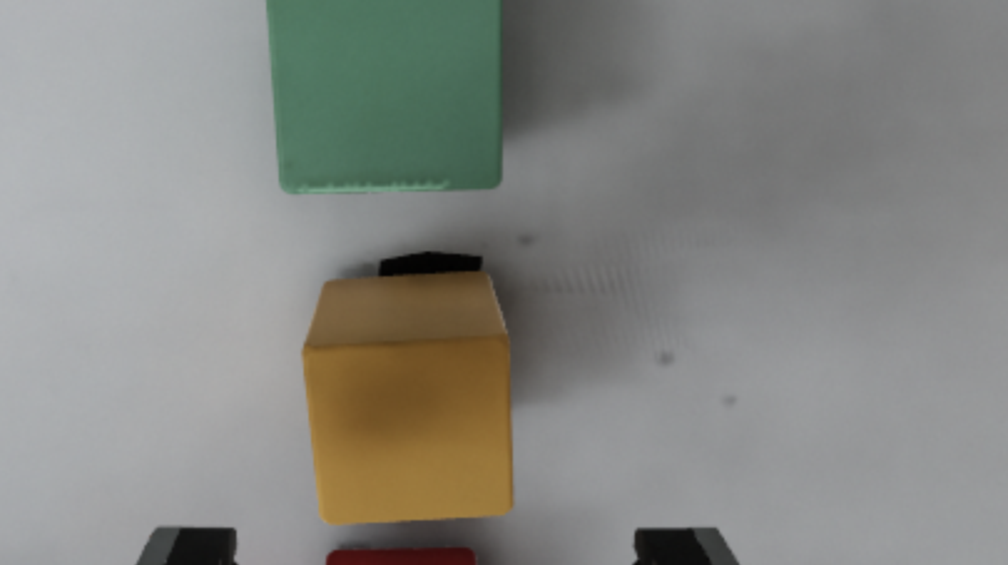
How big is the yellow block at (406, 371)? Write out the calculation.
Real size: about 6.2 cm
Endpoints: (401, 276), (415, 519)
Apparent size = sqrt((415 - 401)^2 + (519 - 276)^2) = 243 px
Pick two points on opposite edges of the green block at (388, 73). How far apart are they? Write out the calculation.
Real size: about 4.6 cm
Endpoints: (271, 76), (502, 71)
Apparent size = sqrt((502 - 271)^2 + (76 - 71)^2) = 231 px
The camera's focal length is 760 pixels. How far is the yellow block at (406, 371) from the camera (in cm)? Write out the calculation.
Distance from the camera = focal length * real size / apparent size = 760 * 6.2 / 243 = 19.4 cm
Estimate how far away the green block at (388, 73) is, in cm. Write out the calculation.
Distance from the camera = focal length * real size / apparent size = 760 * 4.6 / 231 = 15.1 cm
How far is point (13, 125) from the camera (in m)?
0.205
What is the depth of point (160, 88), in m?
0.202
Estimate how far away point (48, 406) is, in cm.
22.8
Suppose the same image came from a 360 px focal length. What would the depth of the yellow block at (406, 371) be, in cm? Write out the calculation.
Distance from the camera = focal length * real size / apparent size = 360 * 6.2 / 243 = 9.2 cm
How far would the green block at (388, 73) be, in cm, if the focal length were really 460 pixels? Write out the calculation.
Distance from the camera = focal length * real size / apparent size = 460 * 4.6 / 231 = 9.2 cm
